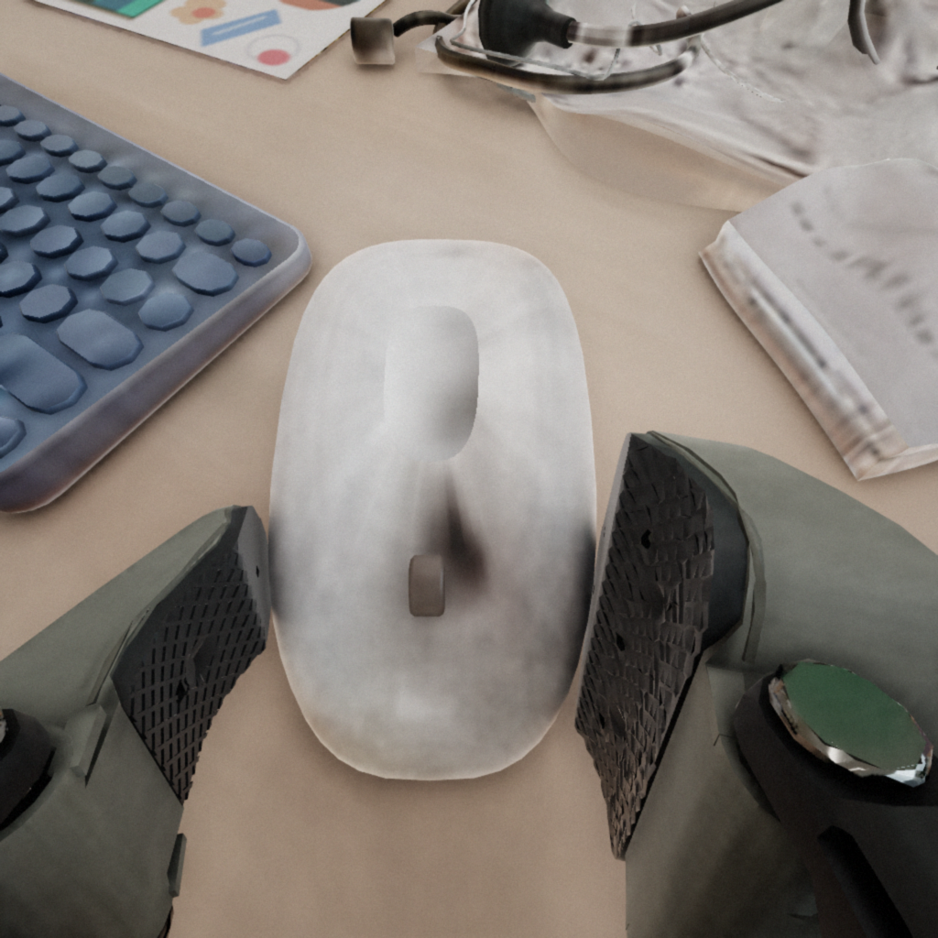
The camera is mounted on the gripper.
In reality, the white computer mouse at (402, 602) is 58mm wide.
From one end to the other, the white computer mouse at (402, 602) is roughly 110mm.
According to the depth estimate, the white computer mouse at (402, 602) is 70mm from the camera.
